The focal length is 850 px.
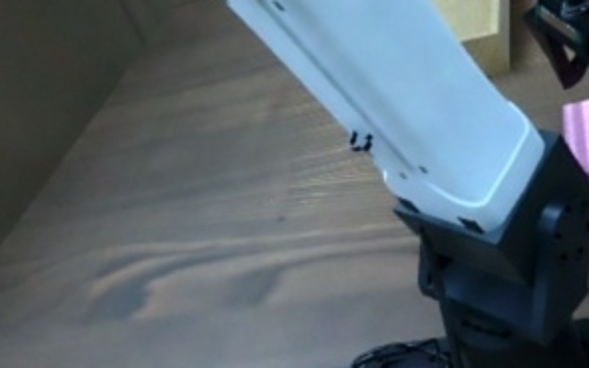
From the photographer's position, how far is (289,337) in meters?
0.616

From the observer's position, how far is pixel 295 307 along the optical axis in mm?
639

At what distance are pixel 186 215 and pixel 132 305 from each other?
110mm

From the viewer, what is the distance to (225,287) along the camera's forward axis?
2.269 ft

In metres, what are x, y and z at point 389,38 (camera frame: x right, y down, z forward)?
(0.035, -0.054, 0.313)

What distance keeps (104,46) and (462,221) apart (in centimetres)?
81.7

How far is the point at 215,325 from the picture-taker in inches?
25.97

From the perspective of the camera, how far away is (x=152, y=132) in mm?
968

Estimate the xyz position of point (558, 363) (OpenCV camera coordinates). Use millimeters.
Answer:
(133, 91, 420)

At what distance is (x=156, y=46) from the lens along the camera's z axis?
1.176m

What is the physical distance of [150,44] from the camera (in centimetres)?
119.0

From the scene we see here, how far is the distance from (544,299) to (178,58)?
80.5 centimetres

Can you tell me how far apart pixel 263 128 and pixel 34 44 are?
29.4cm

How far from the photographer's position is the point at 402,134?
0.333m

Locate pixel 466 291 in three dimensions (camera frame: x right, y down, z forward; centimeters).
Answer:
(8.8, 5.5, 43.0)

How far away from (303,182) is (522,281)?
0.396 meters

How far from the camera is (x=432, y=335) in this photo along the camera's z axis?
0.560 meters
